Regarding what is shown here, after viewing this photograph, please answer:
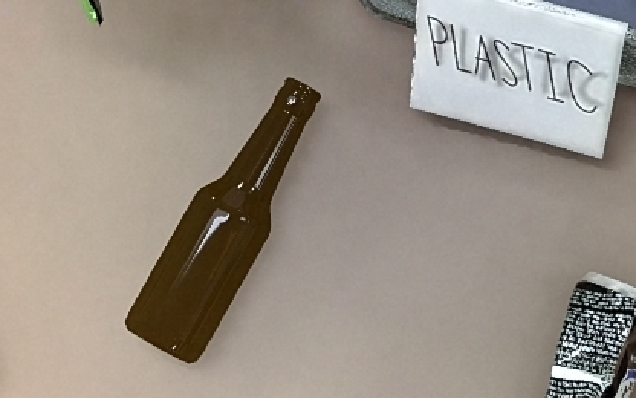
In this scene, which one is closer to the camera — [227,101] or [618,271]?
[618,271]

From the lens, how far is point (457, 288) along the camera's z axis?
112.0cm

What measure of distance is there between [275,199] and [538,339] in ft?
0.64

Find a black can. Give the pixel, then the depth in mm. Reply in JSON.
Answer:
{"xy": [578, 374], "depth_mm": 1049}

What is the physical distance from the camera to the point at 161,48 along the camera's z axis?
120.7 cm

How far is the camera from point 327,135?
1.16 meters

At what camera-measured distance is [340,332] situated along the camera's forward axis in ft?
3.72

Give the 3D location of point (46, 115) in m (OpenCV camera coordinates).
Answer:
(-0.184, -0.057, 1.219)

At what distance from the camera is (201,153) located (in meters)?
1.18

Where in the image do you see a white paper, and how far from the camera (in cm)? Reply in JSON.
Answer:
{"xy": [514, 88], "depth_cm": 107.7}

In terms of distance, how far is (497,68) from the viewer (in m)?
1.07

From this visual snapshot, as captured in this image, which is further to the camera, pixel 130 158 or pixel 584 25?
pixel 130 158

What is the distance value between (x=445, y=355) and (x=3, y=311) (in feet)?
0.99

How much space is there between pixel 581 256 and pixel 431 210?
10.0 centimetres

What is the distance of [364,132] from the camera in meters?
1.16

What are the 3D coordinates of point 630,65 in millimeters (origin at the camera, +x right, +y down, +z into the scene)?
(185, -79, 1058)

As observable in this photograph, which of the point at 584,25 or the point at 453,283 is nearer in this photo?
the point at 584,25

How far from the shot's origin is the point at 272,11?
1.19m

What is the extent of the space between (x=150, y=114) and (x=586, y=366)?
1.134 ft
